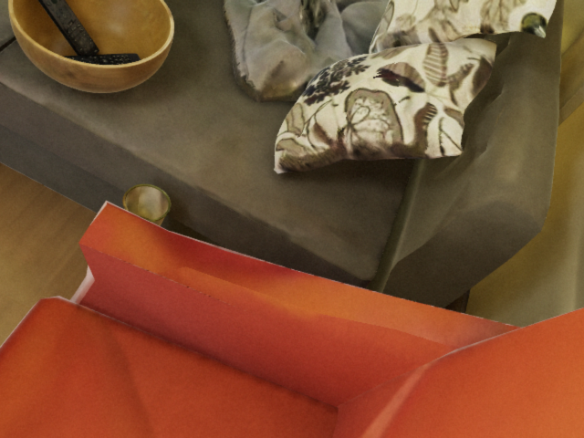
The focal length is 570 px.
Looking through the camera, the dark remote control near (82, 40) is about 108 cm away.
Along the camera's viewing axis, the spot at pixel (333, 290) is 69 cm out.
The spot at pixel (220, 428) lies at roughly 75 cm from the camera.
From the viewpoint of this photo, the spot at pixel (122, 140) is 103 cm away.
